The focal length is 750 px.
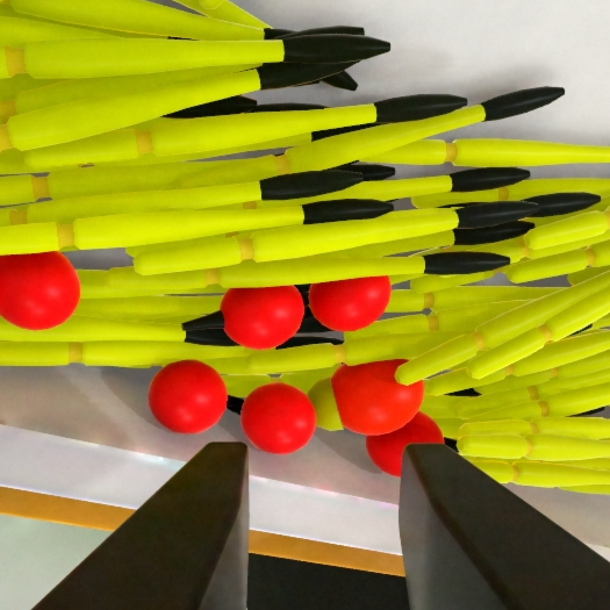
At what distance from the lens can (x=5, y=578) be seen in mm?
613

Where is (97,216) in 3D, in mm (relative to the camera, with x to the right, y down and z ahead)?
(-26, -11, 93)

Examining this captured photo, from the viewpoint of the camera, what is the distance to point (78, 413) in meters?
0.107

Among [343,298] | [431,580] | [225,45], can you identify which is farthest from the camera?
[343,298]

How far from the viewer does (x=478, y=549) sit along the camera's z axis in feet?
0.182

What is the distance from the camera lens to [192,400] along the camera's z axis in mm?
109

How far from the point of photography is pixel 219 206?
0.103 m

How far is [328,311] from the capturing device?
4.41 inches

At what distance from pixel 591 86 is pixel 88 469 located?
95 millimetres

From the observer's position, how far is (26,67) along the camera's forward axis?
85 millimetres

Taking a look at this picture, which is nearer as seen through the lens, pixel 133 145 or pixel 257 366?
pixel 133 145

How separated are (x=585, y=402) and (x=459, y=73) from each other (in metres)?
0.063

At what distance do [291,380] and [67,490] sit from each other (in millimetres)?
39

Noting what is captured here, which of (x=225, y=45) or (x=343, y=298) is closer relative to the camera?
(x=225, y=45)

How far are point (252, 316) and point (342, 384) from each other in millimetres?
22

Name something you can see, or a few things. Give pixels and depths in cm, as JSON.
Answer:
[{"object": "red ball", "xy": [192, 404], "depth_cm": 10.9}]

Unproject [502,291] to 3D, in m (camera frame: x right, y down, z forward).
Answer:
(0.033, -0.002, 0.129)

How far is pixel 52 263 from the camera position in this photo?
96 mm
